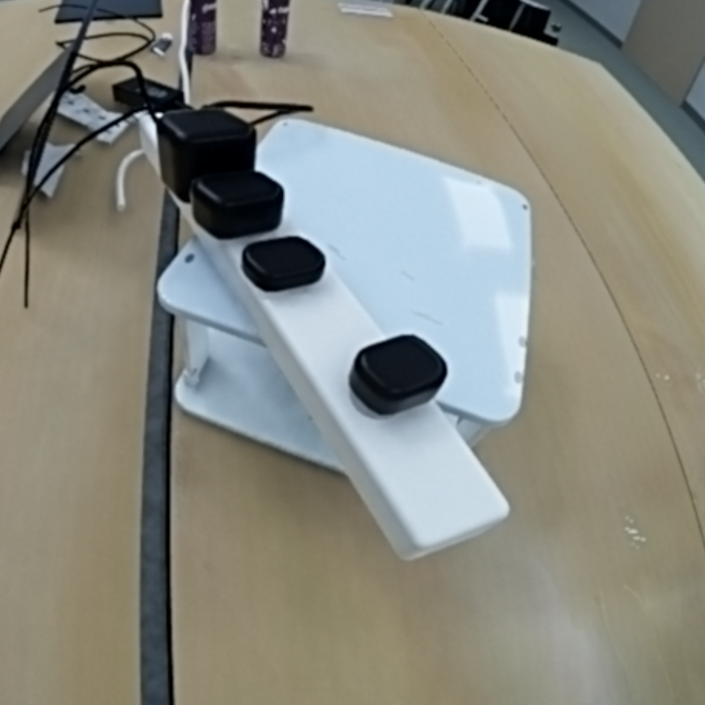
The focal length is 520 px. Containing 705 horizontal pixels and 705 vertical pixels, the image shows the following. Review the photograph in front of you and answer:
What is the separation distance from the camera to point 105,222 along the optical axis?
541mm

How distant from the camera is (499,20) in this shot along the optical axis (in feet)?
4.72

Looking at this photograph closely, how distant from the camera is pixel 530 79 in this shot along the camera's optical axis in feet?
3.26

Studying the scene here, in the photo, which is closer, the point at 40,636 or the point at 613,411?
the point at 40,636

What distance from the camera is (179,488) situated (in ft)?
1.30

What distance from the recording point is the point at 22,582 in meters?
0.32

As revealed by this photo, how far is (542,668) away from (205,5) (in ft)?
3.28

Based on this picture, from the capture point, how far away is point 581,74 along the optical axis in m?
1.10

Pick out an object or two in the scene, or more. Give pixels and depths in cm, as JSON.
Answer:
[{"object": "small black charger", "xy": [384, 367], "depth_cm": 24.3}, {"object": "black screen", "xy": [23, 110], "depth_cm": 53.6}, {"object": "large black charger", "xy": [213, 151], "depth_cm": 28.3}, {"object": "white power strip", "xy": [311, 350], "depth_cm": 27.2}, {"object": "flat black plug", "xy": [284, 257], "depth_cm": 28.3}]

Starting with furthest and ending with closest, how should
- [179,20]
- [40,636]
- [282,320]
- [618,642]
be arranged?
[179,20]
[618,642]
[40,636]
[282,320]

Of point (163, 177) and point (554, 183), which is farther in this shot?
point (554, 183)

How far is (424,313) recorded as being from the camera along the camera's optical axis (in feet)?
1.14

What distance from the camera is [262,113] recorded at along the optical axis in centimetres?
71.7

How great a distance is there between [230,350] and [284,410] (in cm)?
7.7

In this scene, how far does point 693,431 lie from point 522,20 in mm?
1489

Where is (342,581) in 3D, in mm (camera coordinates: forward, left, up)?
(385, 3, -178)

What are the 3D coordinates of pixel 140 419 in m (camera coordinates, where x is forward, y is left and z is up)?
(0.423, 0.181, -0.059)

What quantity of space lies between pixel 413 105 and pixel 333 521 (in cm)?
68.5
